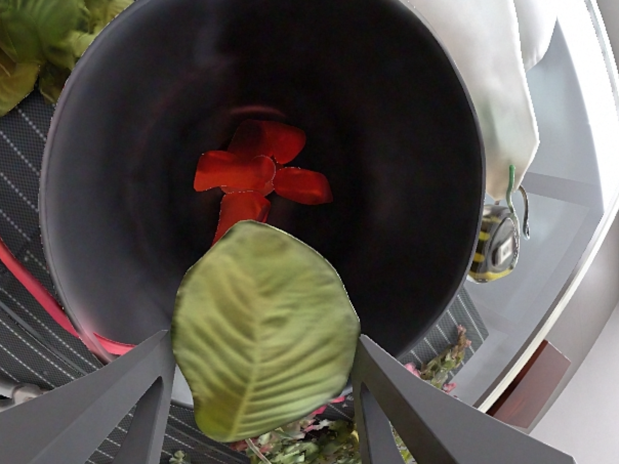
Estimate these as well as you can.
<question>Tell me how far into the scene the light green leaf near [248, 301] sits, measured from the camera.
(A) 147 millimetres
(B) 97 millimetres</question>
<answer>B</answer>
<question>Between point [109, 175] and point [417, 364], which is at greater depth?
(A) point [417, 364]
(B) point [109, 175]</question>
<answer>A</answer>
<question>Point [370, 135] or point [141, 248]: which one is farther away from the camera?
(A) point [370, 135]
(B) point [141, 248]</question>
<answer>A</answer>
